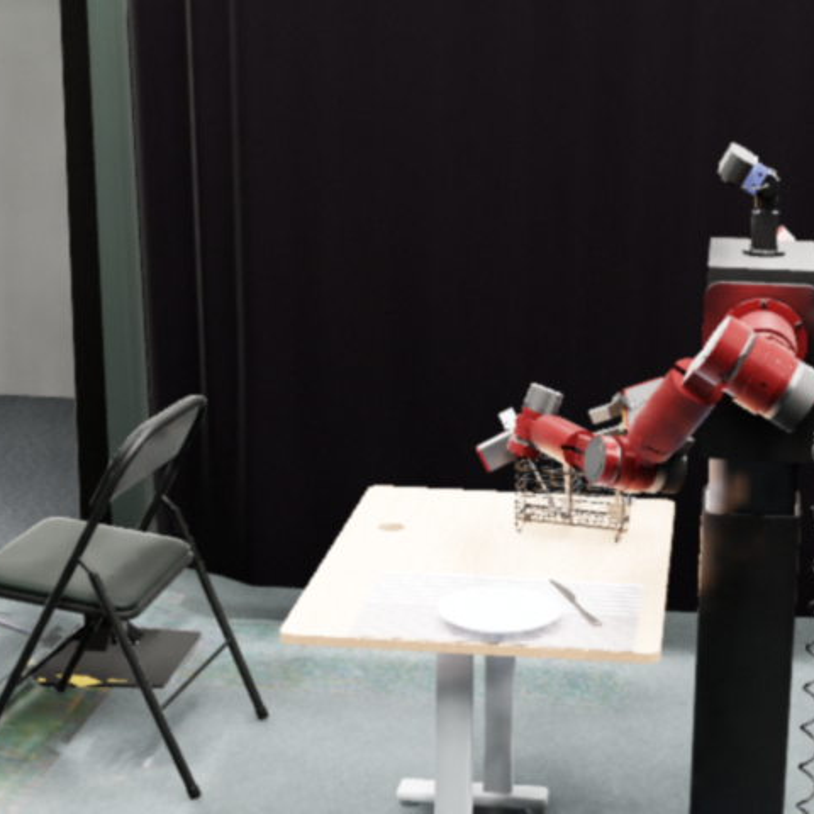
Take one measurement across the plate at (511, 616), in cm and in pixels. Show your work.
Physical span ≈ 20.0 cm
Opposite edges: (437, 609), (563, 609)
Span in pixels = 563 - 437 = 126 px
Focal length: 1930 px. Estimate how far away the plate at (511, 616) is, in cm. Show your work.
Depth = focal length * physical span / span in pixels = 1930 * 20.0 / 126 = 306.3 cm
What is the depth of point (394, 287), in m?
4.413
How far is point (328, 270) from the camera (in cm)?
435.5
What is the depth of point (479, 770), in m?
4.035
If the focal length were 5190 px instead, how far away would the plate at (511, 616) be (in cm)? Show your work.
Depth = focal length * physical span / span in pixels = 5190 * 20.0 / 126 = 823.8 cm
